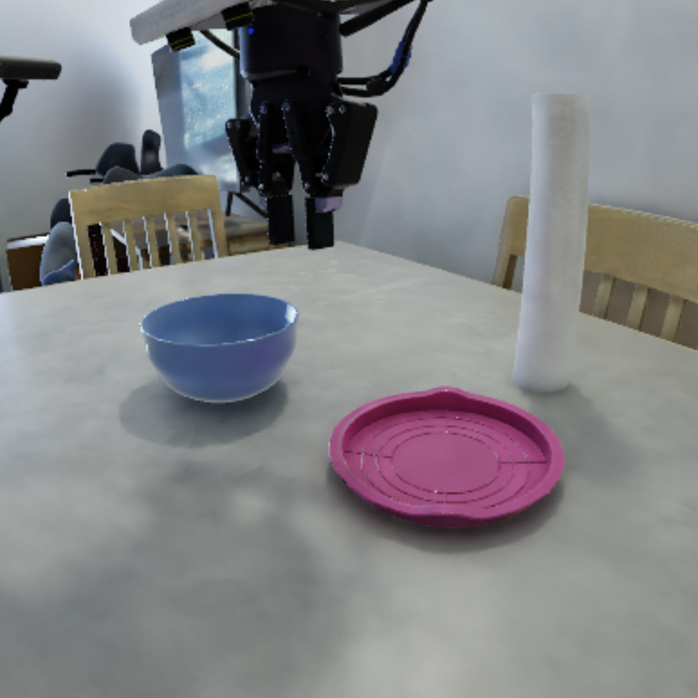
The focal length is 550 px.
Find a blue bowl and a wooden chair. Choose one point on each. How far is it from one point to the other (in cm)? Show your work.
Blue bowl: at (258, 330), depth ~ 57.9 cm
Wooden chair: at (677, 269), depth ~ 60.2 cm
Gap across the image ~ 55.3 cm
Depth gap = 60.2 - 57.9 = 2.3 cm
Total distance = sqrt(gap across the image**2 + depth gap**2) = sqrt(55.3**2 + 2.3**2) = 55.3 cm
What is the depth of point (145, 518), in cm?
34.0
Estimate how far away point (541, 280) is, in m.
0.458
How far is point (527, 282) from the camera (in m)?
0.477
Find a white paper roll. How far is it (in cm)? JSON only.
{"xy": [567, 139], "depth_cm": 41.7}
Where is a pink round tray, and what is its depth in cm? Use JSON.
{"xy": [455, 446], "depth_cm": 40.7}
